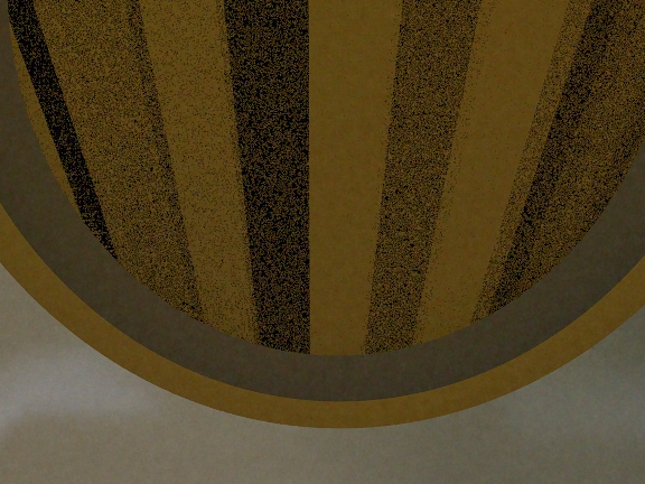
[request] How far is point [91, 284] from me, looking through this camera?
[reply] 0.016 metres
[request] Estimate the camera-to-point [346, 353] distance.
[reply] 0.032 metres
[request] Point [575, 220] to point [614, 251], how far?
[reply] 0.014 metres
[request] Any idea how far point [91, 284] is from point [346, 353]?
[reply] 0.021 metres
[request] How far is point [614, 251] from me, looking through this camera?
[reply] 0.015 metres
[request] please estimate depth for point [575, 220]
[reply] 0.027 metres
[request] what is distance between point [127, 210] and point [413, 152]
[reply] 0.020 metres
